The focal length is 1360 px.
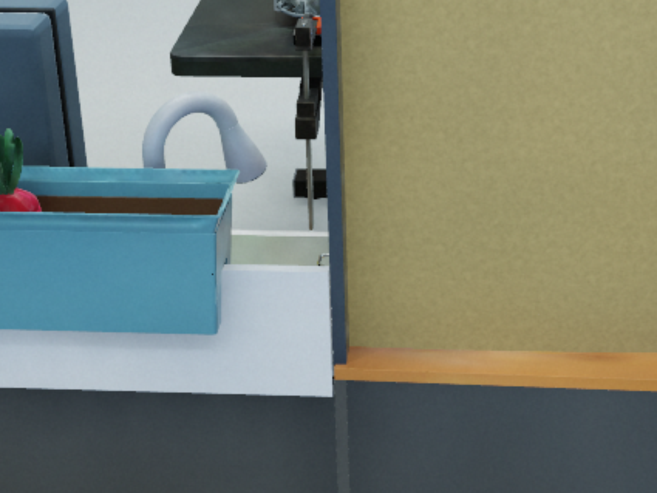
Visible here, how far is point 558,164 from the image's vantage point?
1125 millimetres

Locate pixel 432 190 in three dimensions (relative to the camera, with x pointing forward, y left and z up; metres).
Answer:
(1.151, -0.088, 0.047)

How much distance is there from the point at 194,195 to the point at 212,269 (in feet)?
0.296

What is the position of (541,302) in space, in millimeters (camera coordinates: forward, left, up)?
(1193, -187, -49)

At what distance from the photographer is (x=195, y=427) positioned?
1254mm

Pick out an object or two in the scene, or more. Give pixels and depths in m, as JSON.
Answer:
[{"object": "grey faucet", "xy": [235, 146], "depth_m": 1.249}, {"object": "red toy radish", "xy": [10, 198], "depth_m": 1.149}]

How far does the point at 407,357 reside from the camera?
1.218 metres

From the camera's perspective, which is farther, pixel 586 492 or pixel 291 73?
pixel 291 73

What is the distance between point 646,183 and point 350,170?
0.248 metres

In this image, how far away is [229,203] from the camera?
1.178 m

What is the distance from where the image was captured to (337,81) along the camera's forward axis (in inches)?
42.50

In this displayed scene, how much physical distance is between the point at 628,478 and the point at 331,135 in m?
0.422

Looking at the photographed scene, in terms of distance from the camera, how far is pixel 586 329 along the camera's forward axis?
1.204 metres

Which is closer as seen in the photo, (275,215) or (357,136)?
(357,136)

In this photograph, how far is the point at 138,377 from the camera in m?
1.231

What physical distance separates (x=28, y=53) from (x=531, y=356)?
3.317 feet

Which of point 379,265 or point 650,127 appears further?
point 379,265

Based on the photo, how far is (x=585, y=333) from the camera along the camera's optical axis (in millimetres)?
1205
